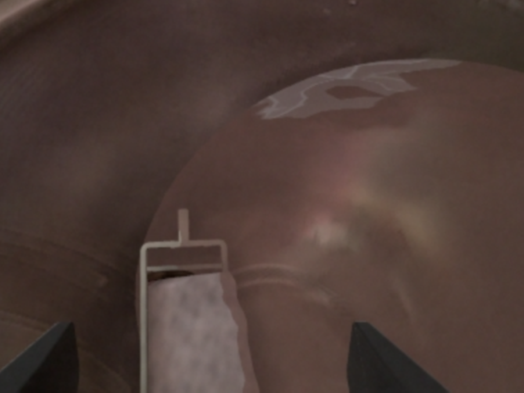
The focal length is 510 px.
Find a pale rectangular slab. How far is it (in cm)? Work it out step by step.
Location: (194, 313)
Edge pixels: (140, 311), (229, 311)
Size in pixels = 229 - 140 = 89 px
True size: about 3.2 cm
Depth = focal length * true size / size in pixels = 510 * 3.2 / 89 = 18.3 cm
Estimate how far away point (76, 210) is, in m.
0.186
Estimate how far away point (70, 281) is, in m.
0.188
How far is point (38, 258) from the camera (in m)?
0.181
